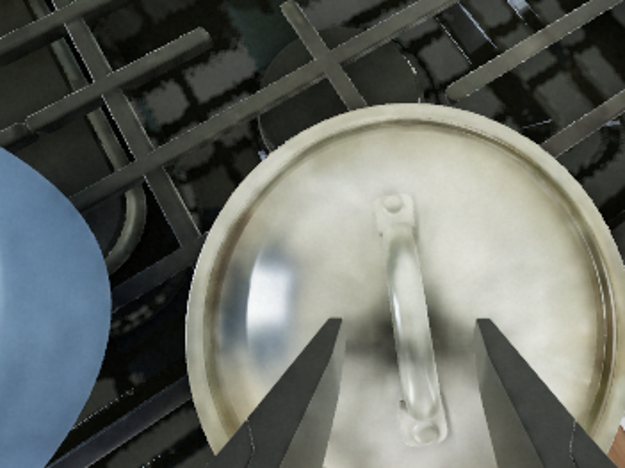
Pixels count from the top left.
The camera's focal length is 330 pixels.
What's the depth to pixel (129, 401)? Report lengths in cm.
Roughly 24.0 centimetres
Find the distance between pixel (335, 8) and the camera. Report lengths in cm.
Roughly 23.9 centimetres
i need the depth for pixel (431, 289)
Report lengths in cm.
Roughly 13.0 centimetres
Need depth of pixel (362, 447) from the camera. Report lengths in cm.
Roughly 14.0 centimetres
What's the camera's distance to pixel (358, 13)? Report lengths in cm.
Roughly 23.3 centimetres
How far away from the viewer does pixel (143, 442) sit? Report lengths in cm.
Roughly 22.0 centimetres
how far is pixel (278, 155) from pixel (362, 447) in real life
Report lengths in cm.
Roughly 13.2 centimetres
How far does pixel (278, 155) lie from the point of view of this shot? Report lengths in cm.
Roughly 16.8 centimetres
